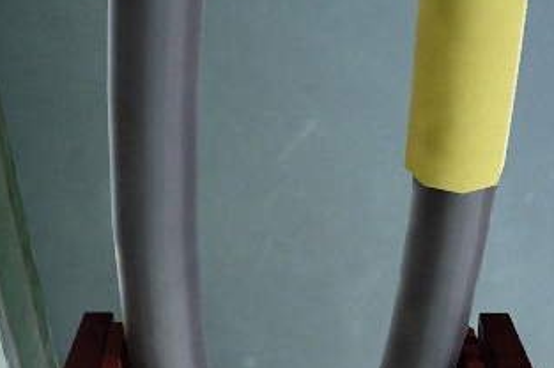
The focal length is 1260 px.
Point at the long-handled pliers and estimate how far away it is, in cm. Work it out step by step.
Pixel: (430, 324)
Endpoints: (407, 126), (507, 136)
Size in pixels = √((507 - 407)² + (136 - 126)²) = 100 px
Actual size ≈ 1.1 cm
Depth = focal length · actual size / size in pixels = 1260 · 1.1 / 100 = 13.9 cm
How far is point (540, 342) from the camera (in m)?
0.476
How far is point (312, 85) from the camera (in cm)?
41.1
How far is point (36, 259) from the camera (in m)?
0.454
